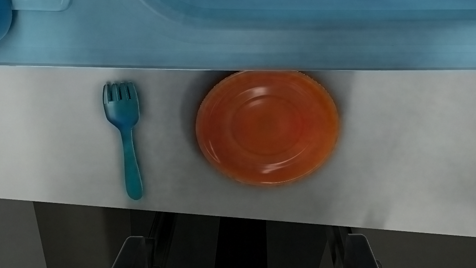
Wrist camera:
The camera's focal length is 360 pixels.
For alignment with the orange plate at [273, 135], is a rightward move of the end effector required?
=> Yes
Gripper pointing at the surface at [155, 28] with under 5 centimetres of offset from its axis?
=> No
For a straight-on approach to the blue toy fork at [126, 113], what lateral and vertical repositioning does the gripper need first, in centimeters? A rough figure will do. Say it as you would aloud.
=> Left by nine centimetres, up by one centimetre
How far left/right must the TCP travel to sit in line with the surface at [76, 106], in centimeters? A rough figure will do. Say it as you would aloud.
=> Left by twelve centimetres
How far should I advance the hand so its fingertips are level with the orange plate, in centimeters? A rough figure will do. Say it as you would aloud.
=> Twelve centimetres
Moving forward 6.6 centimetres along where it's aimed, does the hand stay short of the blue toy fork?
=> Yes
